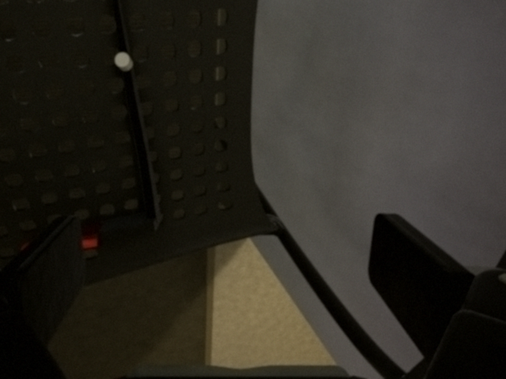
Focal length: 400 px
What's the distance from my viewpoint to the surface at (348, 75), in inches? 17.5
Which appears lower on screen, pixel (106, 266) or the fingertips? pixel (106, 266)
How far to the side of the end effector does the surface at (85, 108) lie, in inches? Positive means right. -4.1
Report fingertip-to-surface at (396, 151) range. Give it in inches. 12.6
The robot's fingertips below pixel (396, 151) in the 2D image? yes
